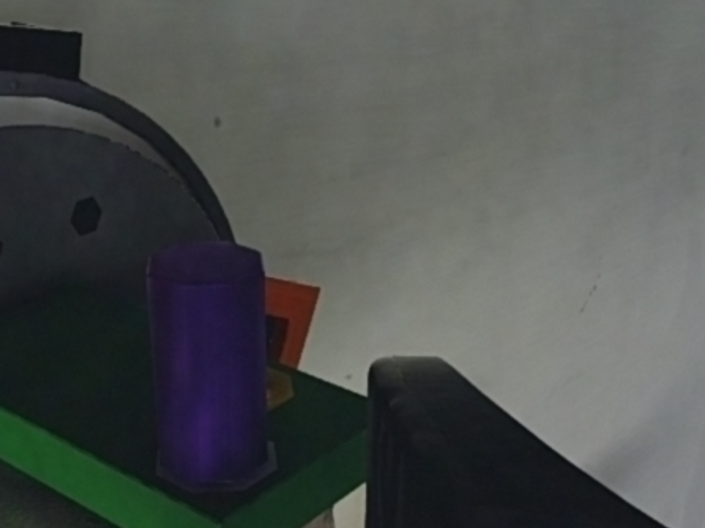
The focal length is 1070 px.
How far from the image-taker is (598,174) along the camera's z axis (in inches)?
21.52

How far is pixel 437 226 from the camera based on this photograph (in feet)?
1.422

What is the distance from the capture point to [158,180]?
187 mm

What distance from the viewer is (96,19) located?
0.272 metres

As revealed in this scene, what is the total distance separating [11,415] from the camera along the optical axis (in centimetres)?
13.7

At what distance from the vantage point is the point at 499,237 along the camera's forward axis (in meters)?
0.479

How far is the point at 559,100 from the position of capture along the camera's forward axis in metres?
0.491

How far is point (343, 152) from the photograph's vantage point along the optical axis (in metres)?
0.370

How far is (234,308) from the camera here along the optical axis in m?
0.115
